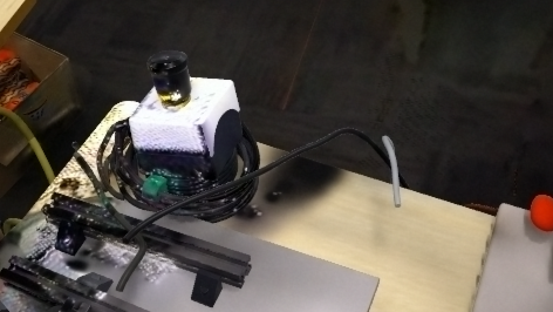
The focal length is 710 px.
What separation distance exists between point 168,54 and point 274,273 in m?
0.211

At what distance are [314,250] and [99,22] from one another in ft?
5.697

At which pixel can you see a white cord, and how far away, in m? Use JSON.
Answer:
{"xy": [386, 141], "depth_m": 0.637}

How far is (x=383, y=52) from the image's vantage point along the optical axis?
2.061 metres

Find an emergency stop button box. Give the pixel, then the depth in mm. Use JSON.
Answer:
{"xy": [184, 130], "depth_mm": 610}

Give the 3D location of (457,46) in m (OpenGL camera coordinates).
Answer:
(0.527, 0.319, -2.066)

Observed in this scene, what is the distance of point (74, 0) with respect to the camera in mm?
2275

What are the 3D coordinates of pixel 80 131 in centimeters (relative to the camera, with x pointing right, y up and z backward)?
(-52.7, 6.5, -189.7)

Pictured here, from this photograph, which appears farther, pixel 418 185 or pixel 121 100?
pixel 121 100

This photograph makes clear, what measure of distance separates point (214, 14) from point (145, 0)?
241 millimetres

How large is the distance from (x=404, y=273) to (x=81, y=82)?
62.37 inches

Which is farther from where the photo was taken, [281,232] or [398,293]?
[281,232]

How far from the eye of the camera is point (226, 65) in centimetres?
204.9

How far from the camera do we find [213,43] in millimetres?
2111

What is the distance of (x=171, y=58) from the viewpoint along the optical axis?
1.989ft

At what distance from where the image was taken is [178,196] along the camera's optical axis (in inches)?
25.22

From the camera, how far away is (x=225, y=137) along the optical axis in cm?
64.9

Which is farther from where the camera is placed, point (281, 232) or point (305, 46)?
point (305, 46)

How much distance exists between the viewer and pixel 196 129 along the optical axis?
1.984ft
